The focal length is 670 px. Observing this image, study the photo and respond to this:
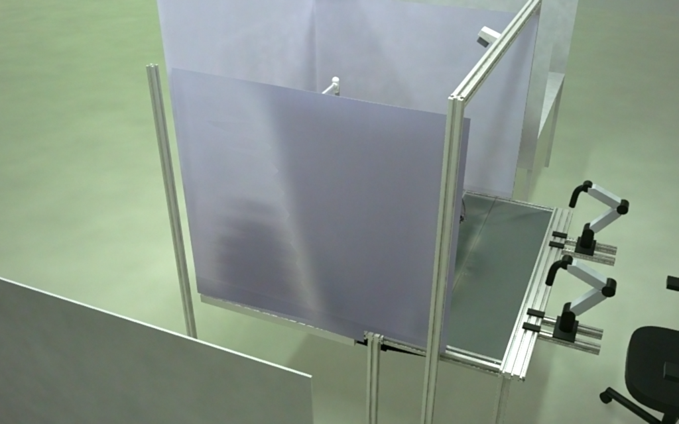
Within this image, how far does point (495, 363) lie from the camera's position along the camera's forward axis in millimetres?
2399

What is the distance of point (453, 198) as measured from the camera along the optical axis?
6.848 ft

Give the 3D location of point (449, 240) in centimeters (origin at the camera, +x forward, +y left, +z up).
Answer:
(216.8, -35.5, -9.1)

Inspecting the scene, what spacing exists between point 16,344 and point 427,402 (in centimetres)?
156.3

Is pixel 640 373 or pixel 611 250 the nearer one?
pixel 640 373

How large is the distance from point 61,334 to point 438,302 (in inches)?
50.56

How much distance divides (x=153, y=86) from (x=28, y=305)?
3.912ft

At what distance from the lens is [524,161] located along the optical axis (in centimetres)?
408.5

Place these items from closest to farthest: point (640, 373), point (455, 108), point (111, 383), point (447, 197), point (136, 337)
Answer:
point (136, 337)
point (111, 383)
point (455, 108)
point (447, 197)
point (640, 373)

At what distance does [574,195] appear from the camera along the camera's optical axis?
114.67 inches

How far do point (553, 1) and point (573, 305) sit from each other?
73.11 inches

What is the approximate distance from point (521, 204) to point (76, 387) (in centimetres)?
244.1

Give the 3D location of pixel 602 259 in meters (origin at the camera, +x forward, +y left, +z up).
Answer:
(2.954, -1.151, -0.208)

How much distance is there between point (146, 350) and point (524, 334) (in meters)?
1.67

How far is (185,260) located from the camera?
2752 millimetres

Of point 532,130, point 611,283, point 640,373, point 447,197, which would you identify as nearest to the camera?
point 447,197

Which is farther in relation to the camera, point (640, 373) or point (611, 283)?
point (640, 373)

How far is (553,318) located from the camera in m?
2.61

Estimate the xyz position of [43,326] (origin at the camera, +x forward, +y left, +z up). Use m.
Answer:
(1.369, 0.600, -0.232)

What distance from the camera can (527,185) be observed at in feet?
13.66

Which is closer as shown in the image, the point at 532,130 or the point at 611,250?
the point at 611,250

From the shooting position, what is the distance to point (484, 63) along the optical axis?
219.4 cm

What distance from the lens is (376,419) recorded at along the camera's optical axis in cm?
282.0
